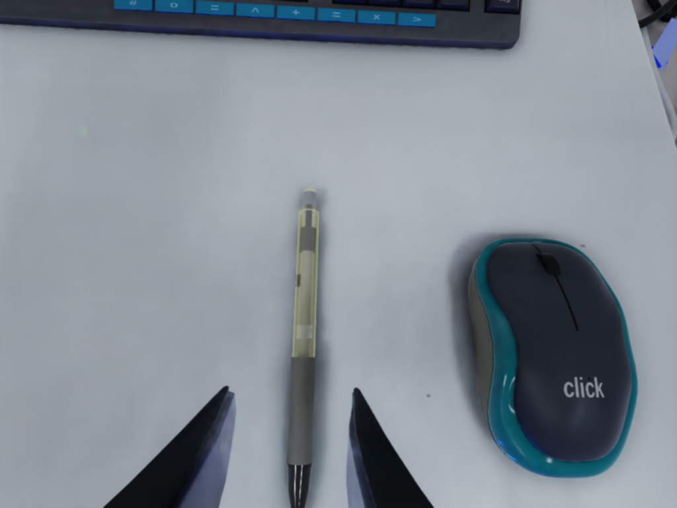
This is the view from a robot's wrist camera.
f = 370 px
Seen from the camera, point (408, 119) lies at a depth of 7.9 in.
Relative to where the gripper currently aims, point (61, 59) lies 5.5 in left and 3.3 in up.
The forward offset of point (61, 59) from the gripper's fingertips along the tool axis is 6.4 in.
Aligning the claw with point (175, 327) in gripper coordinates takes 2.4 in left and 0.9 in down.
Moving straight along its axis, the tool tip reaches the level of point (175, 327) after 2.6 in.
